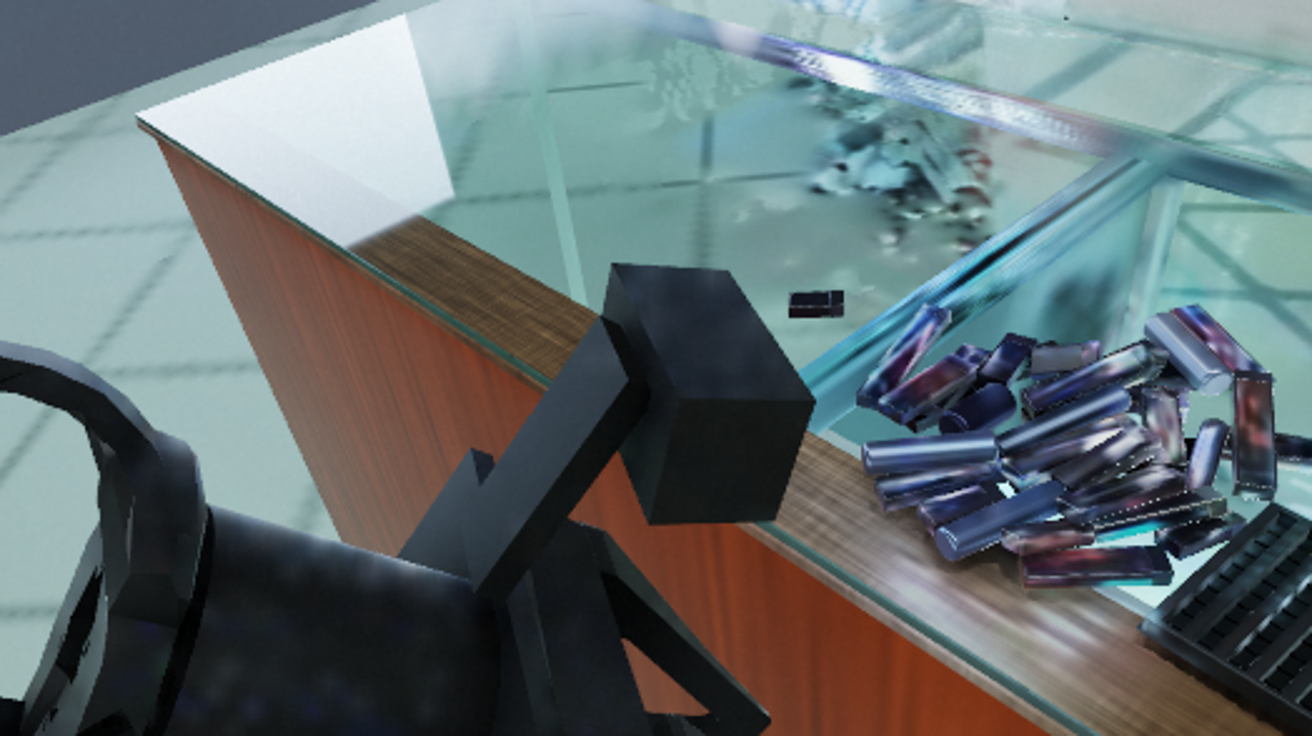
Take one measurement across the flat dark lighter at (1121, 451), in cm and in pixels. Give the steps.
Real span ≈ 6.2 cm
Edges: (1064, 485), (1154, 433)
Span in the image = √((1154 − 1064)² + (485 − 433)²) = 104 px
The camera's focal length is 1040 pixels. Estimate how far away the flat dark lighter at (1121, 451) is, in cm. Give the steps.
Distance from the camera = focal length × real span / span in the image = 1040 × 6.2 / 104 = 62.0 cm
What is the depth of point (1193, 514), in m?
0.58
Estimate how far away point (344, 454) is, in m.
1.44
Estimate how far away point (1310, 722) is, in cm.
48.6
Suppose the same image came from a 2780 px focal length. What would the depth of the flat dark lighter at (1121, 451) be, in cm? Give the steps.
Distance from the camera = focal length × real span / span in the image = 2780 × 6.2 / 104 = 165.7 cm
